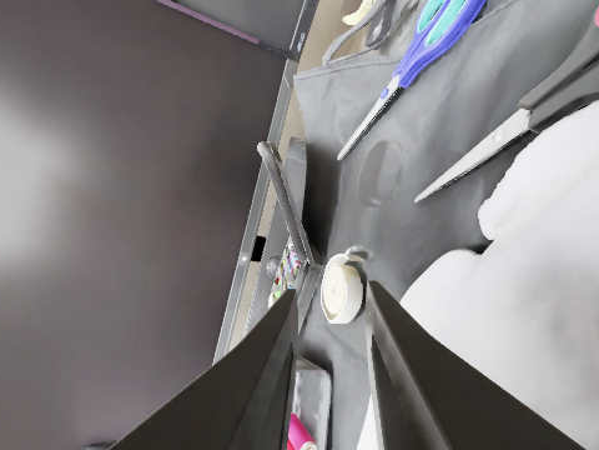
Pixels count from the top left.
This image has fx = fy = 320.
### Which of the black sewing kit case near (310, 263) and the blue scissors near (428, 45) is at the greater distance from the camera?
I'd go with the black sewing kit case.

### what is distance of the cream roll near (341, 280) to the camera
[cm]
The camera is 28.5 cm from the cream roll near (341, 280).

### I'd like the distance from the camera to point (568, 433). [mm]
100 mm from the camera.

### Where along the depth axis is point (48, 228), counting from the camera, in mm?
Maybe 445 mm.

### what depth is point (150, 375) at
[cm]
That's 50.0 cm.

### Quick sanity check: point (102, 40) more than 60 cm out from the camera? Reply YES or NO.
NO

